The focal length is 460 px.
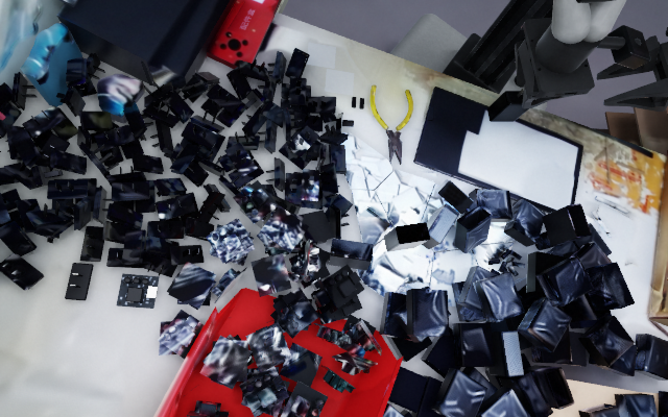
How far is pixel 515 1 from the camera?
1013 mm

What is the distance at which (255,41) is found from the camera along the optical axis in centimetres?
65.8

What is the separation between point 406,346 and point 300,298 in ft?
0.481

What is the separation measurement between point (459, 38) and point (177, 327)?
1.197m

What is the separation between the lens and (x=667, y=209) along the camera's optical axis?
709mm

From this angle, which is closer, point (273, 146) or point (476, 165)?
point (273, 146)

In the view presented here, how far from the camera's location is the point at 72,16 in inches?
21.89

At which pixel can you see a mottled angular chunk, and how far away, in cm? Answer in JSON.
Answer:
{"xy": [286, 223], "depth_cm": 52.5}

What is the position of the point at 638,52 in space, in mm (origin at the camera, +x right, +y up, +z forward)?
(358, 184, 541)

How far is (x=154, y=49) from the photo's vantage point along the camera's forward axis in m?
0.571

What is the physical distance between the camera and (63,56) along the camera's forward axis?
575 millimetres

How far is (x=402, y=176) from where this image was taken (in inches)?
25.50

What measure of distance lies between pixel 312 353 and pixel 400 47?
103.5cm

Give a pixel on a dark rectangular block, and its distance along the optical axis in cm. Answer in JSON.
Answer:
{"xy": [156, 247], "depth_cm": 53.5}

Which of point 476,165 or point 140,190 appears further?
point 476,165

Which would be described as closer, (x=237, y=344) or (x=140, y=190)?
(x=237, y=344)

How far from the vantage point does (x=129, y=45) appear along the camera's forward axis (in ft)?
1.847

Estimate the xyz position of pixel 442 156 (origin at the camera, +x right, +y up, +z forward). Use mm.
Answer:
(157, 75, 669)

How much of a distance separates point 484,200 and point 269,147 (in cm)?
30.3
